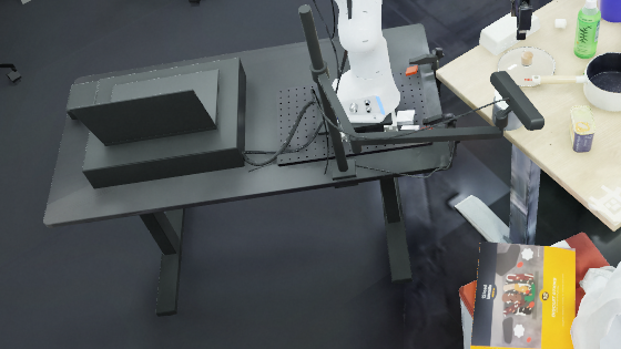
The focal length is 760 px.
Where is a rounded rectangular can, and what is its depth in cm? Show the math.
Location: (584, 134)
Endpoints: (582, 105), (582, 152)
Apparent size = 152 - 105 = 47 px
Physical size ≈ 12.9 cm
Distance from the camera = focal length × physical size / apparent size = 760 × 12.9 / 47 = 208.6 cm
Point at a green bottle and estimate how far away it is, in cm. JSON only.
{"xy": [589, 39], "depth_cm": 220.1}
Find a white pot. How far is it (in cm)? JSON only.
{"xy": [604, 71], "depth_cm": 221.7}
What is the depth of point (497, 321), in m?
1.930
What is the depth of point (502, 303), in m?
1.960
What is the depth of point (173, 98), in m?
2.021
